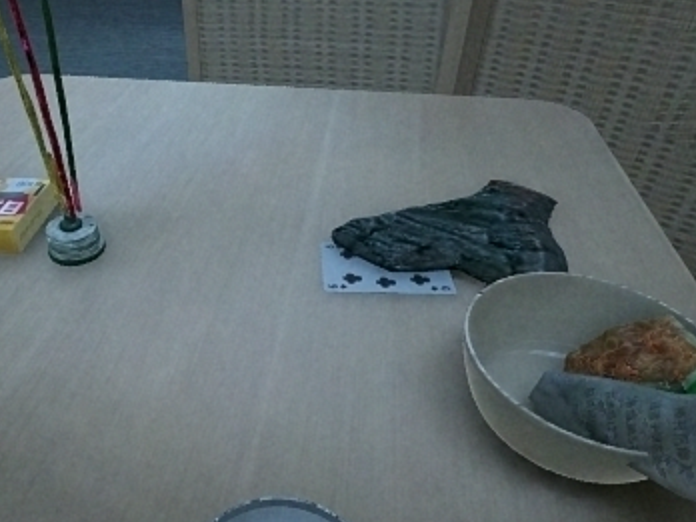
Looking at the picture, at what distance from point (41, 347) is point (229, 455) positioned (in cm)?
14.0

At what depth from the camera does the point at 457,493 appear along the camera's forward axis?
0.27 meters

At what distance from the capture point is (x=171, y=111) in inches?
23.88

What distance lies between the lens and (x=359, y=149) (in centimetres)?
55.8

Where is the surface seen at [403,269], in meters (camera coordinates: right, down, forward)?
(0.034, 0.006, 0.397)

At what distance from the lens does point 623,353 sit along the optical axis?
30.1 centimetres

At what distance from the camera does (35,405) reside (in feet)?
0.92

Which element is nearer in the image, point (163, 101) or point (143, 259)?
point (143, 259)

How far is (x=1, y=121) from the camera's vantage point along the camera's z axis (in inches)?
22.10

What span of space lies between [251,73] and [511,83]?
45.0 cm

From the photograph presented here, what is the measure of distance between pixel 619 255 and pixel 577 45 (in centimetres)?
51.6

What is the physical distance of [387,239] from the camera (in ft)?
1.35

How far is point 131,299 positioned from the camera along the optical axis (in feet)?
1.17

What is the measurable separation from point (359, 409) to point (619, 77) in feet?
2.36

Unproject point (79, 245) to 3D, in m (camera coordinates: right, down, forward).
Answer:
(-0.190, -0.012, 0.371)

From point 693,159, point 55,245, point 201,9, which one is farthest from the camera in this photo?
point 201,9

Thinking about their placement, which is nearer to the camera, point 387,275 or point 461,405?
point 461,405
